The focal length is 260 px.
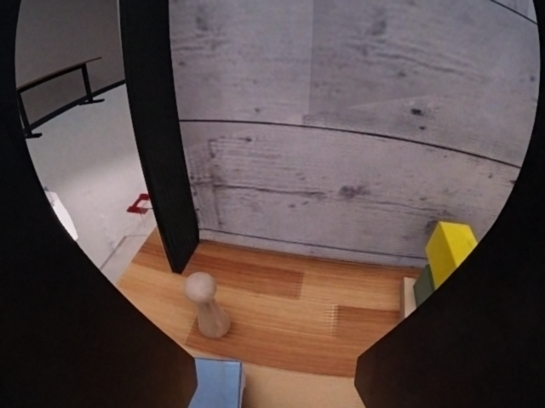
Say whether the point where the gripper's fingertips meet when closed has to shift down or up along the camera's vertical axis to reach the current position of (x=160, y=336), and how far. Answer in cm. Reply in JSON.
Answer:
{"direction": "up", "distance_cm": 2.4}

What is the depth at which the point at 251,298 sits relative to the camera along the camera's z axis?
19.6 cm

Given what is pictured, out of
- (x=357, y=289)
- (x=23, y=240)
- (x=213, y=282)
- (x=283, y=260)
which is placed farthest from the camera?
(x=283, y=260)

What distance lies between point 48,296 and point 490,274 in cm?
5.6

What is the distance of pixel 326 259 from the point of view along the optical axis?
22.8 centimetres

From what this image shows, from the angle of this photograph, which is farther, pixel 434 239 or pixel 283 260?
pixel 283 260

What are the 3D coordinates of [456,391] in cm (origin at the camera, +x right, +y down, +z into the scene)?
(2.9, 2.9, 2.6)

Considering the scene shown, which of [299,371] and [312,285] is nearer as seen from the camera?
[299,371]

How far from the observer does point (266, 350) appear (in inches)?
6.33

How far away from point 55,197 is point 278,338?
49.6 centimetres

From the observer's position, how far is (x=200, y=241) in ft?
0.805

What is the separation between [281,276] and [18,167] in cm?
20.9

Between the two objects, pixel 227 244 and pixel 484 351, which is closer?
pixel 484 351

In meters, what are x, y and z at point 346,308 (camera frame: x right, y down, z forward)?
(0.058, 0.082, 0.187)

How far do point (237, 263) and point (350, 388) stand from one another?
0.141m

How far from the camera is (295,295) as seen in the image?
199mm

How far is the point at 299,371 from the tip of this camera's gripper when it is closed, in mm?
100

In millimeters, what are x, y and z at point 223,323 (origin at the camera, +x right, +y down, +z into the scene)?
(-34, 84, 166)

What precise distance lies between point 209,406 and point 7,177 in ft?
0.466

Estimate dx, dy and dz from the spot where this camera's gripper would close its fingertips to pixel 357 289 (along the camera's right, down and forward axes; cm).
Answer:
(7.0, 1.8, 13.2)

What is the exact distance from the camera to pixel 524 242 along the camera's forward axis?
0.020m

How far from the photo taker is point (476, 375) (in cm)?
2.3

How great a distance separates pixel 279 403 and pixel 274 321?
0.206 ft

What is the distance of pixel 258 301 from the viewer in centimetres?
19.4

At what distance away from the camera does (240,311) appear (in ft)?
0.611

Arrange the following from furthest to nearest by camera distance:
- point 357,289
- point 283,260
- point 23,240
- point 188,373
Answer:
point 283,260
point 357,289
point 188,373
point 23,240

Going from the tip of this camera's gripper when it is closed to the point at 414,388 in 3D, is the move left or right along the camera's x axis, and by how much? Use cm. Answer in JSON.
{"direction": "right", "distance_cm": 2.7}
